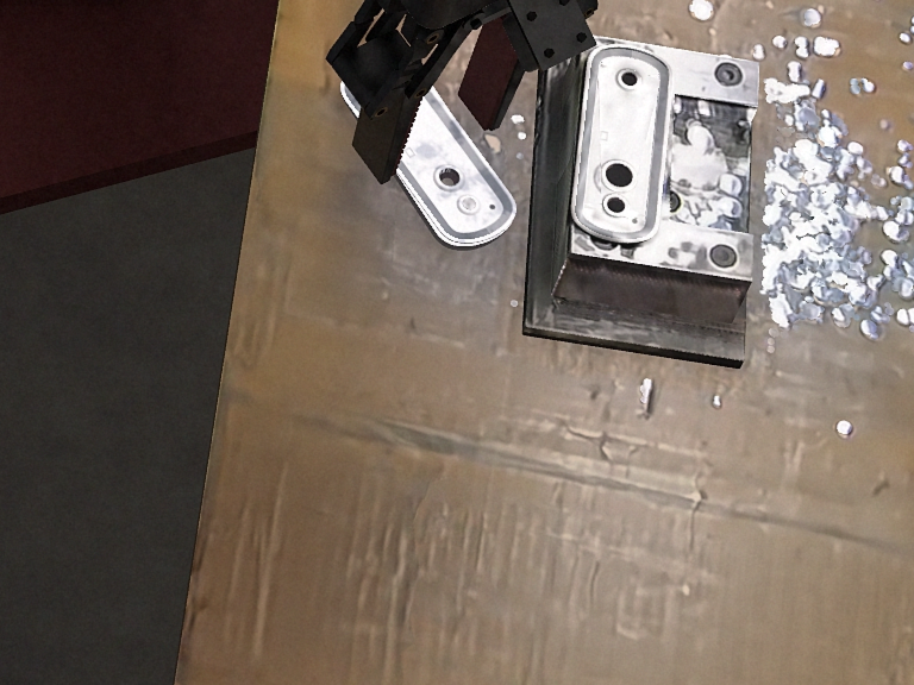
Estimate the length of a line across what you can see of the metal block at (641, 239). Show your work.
Actual size: about 13.3 cm
Edges: (634, 353), (653, 45)
Size in the image = sqrt((653 - 634)^2 + (353 - 45)^2) = 309 px
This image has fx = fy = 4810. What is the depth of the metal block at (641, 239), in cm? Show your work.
Depth = focal length * actual size / size in the image = 4810 * 13.3 / 309 = 207.0 cm
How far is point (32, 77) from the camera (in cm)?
286.2
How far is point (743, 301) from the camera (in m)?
2.019
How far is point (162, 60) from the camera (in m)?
2.885
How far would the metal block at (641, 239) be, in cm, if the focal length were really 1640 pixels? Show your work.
Depth = focal length * actual size / size in the image = 1640 * 13.3 / 309 = 70.6 cm
